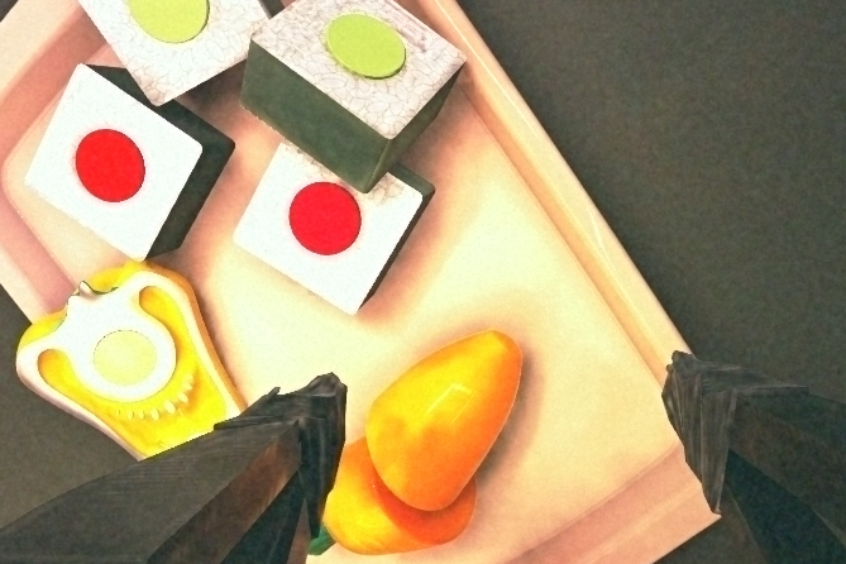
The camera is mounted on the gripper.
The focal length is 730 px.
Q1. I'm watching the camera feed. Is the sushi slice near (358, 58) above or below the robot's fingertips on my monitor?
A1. Above

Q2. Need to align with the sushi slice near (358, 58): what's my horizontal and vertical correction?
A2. Left 3 cm, up 5 cm

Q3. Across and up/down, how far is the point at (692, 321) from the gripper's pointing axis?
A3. Right 6 cm, down 2 cm

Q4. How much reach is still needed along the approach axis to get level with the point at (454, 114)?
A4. Approximately 7 cm

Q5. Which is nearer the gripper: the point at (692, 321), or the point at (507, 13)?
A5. The point at (692, 321)

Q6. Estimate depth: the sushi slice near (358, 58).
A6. Approximately 16 cm

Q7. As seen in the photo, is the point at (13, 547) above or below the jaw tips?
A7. Below

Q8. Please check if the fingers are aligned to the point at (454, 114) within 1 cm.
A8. No

